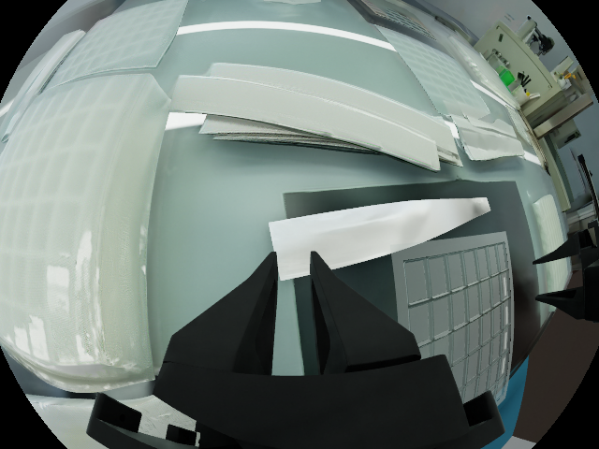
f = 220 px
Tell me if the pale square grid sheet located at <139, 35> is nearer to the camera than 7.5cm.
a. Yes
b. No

b

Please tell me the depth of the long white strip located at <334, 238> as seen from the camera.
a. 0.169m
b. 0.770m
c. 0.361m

a

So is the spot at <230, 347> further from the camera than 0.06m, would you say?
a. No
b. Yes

a

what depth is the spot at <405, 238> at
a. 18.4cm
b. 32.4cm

a

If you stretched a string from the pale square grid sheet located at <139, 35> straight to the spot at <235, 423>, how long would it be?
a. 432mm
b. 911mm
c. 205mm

a

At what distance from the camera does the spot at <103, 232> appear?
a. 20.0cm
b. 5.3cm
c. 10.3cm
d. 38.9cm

c

